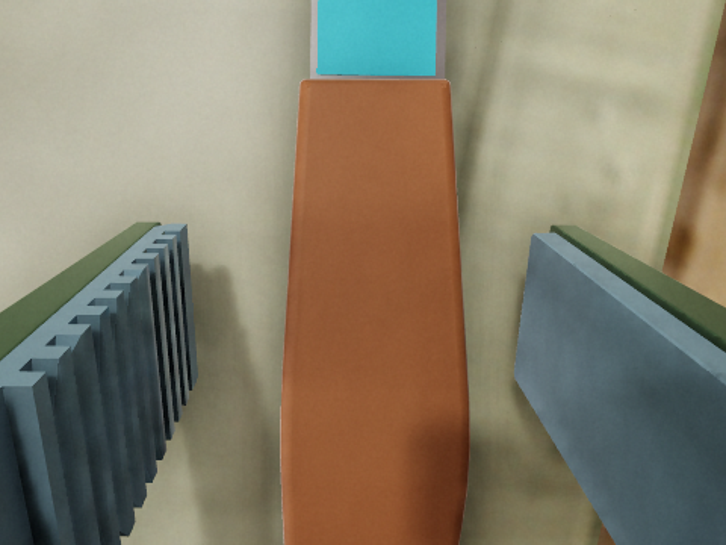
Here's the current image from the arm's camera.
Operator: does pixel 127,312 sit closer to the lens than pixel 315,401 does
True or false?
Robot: true
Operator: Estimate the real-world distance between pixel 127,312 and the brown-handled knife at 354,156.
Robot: That's roughly 4.2 cm.
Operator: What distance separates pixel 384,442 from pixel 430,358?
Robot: The distance is about 1.4 cm.
